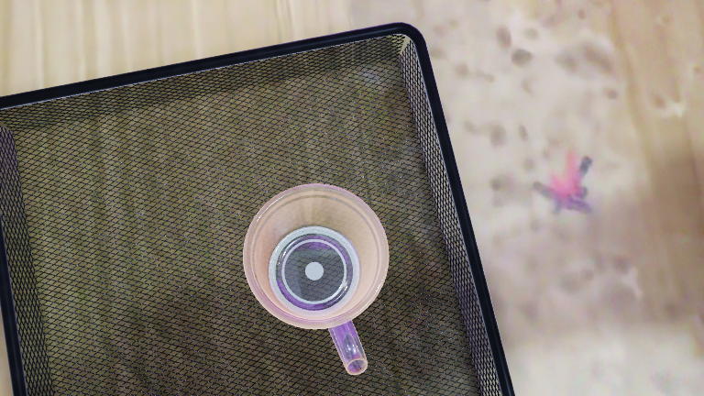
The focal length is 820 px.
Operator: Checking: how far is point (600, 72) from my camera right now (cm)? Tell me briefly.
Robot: The depth of point (600, 72) is 53.6 cm.
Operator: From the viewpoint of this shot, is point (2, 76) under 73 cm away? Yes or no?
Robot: yes
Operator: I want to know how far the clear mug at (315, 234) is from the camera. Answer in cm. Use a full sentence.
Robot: From the viewpoint of this photo, the clear mug at (315, 234) is 49.2 cm away.
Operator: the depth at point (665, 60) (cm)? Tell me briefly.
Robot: Point (665, 60) is at a depth of 54.1 cm.
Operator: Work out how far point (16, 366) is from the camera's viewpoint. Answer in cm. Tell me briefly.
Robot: The photo places point (16, 366) at a depth of 44.6 cm.
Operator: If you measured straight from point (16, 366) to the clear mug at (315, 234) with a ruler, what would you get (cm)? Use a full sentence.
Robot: The estimated distance from the clear mug at (315, 234) to point (16, 366) is 18.1 cm.
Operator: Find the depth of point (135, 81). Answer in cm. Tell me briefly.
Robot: Looking through the camera, point (135, 81) is about 48.1 cm away.
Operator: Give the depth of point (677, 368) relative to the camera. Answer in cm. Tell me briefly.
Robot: The range from the camera to point (677, 368) is 50.2 cm.
